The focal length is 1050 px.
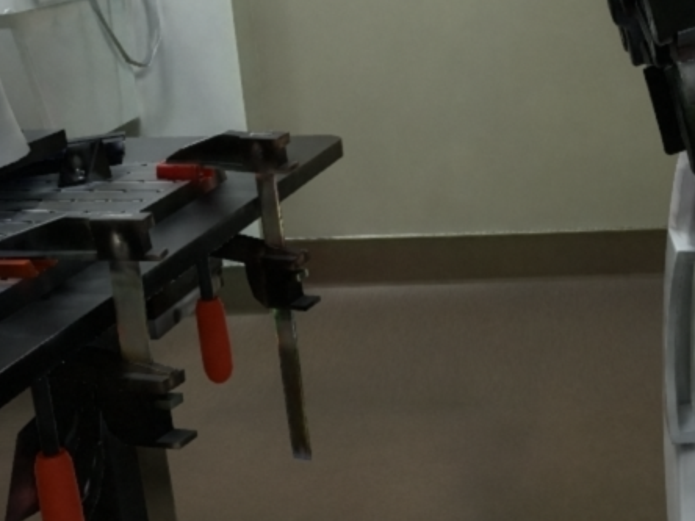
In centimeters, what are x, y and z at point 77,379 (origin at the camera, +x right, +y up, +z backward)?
(-14.8, -6.6, -59.2)

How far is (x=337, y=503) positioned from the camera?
1.76 meters

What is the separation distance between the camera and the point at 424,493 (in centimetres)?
176.3

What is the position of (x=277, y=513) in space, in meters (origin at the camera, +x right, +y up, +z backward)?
(-0.114, -0.422, -1.751)

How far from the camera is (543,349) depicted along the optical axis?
2.28m

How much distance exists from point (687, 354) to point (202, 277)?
0.44m

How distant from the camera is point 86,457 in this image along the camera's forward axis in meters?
0.66

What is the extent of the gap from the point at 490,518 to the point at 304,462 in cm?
39.2

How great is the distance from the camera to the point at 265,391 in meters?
2.21

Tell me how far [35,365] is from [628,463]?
57.30 inches

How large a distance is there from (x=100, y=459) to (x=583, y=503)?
1.18 meters

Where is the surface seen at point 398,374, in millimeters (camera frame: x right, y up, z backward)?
(110, -244, -2229)

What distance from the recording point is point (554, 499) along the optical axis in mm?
1702

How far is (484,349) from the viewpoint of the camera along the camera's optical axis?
231.2 cm

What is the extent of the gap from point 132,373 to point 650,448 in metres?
1.44

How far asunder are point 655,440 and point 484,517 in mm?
390

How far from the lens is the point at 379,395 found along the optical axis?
84.40 inches

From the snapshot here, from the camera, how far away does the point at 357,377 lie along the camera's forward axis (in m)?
2.23
